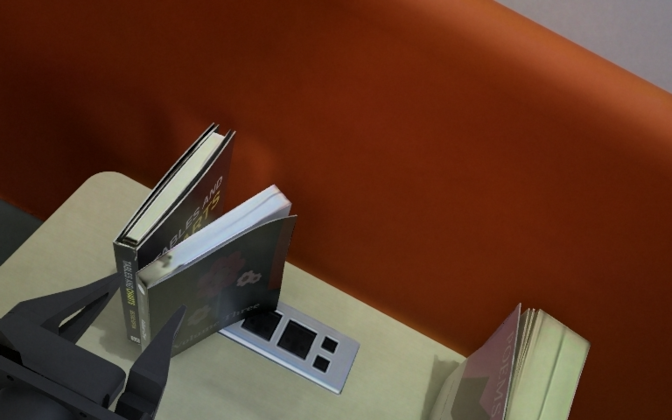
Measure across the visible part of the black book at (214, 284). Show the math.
Actual span ≈ 15.9 cm
Opposite edges: (140, 330), (292, 236)
Span in pixels = √((292 − 140)² + (330 − 236)²) = 179 px
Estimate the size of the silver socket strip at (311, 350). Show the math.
Actual span ≈ 13.1 cm
Opposite edges: (249, 317), (349, 370)
Span in pixels = √((349 − 249)² + (370 − 317)²) = 113 px
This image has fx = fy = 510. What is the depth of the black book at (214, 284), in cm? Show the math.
Distance from the camera = focal length × actual span ÷ span in pixels = 510 × 15.9 ÷ 179 = 45.3 cm
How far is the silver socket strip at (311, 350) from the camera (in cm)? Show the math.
Distance from the camera = focal length × actual span ÷ span in pixels = 510 × 13.1 ÷ 113 = 59.1 cm
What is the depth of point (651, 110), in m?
0.357
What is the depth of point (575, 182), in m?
0.403
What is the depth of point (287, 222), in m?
0.457
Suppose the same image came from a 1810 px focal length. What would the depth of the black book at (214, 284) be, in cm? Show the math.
Distance from the camera = focal length × actual span ÷ span in pixels = 1810 × 15.9 ÷ 179 = 160.8 cm
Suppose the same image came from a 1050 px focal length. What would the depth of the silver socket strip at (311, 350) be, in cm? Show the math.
Distance from the camera = focal length × actual span ÷ span in pixels = 1050 × 13.1 ÷ 113 = 121.7 cm
